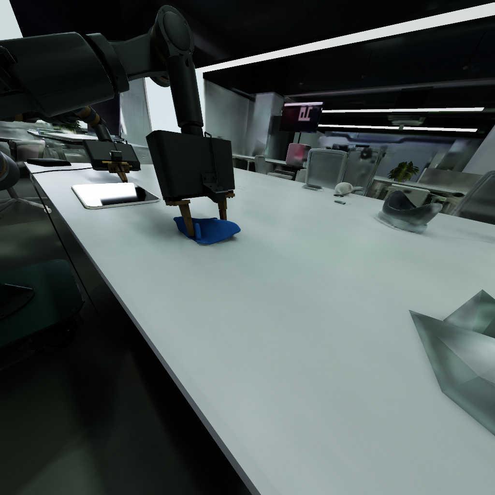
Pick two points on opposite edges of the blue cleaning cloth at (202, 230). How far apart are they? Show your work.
True span ≈ 12.2 cm
Edges: (178, 230), (239, 231)
Apparent span = √((239 - 178)² + (231 - 230)²) = 61 px
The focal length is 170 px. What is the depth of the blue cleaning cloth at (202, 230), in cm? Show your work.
Distance from the camera = focal length · true span / apparent span = 170 · 12.2 / 61 = 34.0 cm
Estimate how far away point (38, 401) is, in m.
0.628
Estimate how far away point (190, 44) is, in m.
0.252
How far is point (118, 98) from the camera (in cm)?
95.4
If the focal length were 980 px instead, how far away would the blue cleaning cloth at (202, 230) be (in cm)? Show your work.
Distance from the camera = focal length · true span / apparent span = 980 · 12.2 / 61 = 196.0 cm
